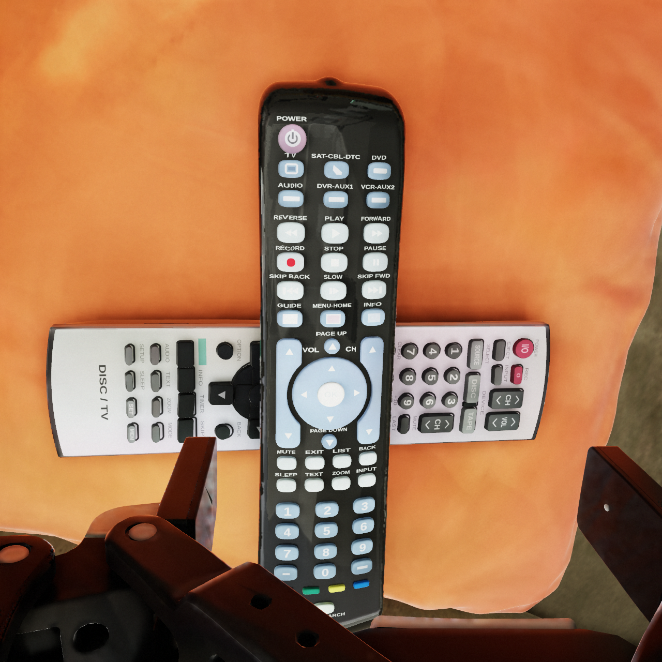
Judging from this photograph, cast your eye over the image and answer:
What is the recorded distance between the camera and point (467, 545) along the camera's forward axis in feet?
1.03

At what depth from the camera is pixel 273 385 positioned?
232mm

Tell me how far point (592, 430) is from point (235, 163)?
0.20 m

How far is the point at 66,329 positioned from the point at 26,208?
0.157 feet

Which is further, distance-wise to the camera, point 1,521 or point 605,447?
point 1,521

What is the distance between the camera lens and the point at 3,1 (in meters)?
0.23

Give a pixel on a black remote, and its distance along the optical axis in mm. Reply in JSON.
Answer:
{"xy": [323, 277], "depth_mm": 225}

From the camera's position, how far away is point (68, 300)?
0.845 feet

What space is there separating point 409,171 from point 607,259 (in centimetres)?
10.1

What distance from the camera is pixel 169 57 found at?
0.24 meters

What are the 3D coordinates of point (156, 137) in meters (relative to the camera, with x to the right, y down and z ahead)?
(-0.062, -0.069, 0.246)

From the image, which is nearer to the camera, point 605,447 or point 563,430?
point 605,447

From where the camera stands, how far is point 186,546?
106 mm

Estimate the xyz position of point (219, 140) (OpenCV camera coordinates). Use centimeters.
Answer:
(-4.0, -6.9, 24.9)

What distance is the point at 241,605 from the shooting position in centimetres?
8.7

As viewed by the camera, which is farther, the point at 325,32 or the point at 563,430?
the point at 563,430

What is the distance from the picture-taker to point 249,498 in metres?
0.29

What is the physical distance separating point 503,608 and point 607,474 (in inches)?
9.51
